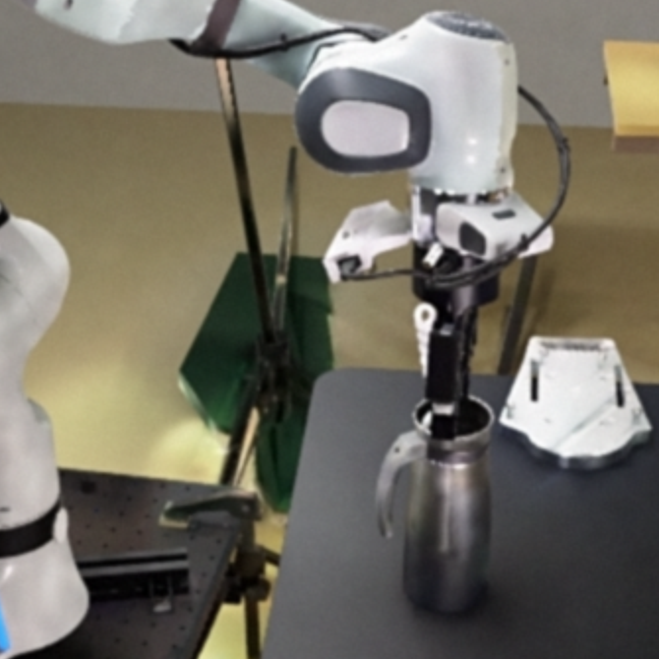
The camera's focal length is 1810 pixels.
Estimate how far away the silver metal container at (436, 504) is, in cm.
196.7
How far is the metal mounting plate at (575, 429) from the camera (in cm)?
238.2
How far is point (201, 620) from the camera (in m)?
1.920
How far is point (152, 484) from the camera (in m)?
2.079
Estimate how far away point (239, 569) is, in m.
2.039
